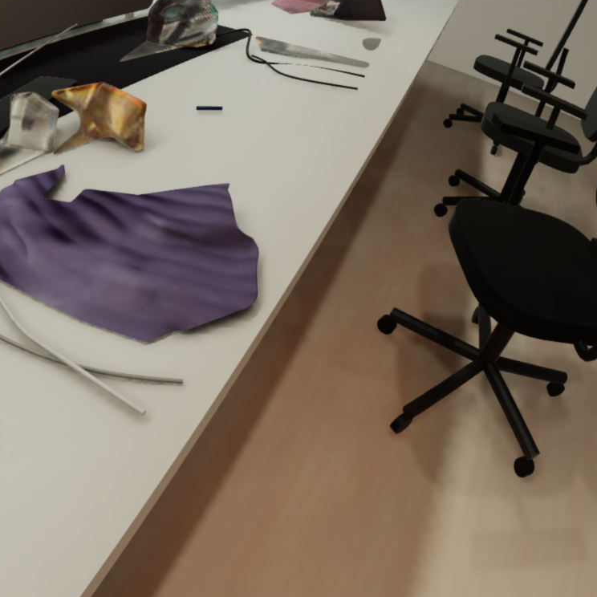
The purple cloth near column 119, row 240 — depth? 46.2 cm.
Of the long grey tapered strip near column 264, row 43 and the white cable near column 44, row 347, which lies nearer to the camera? The white cable.
Depth of the golden bag near column 106, row 117 from the viewer? 60.1 cm.
how far past pixel column 455, row 556 is pixel column 489, row 394, depth-wise 41.3 cm.
camera to pixel column 546, row 553 distance pls 112.8 cm.
What is the distance between the camera and pixel column 62, row 193? 52.4 cm.
Between pixel column 13, row 574 and pixel column 194, row 558, which is at greater depth? Pixel column 194, row 558.
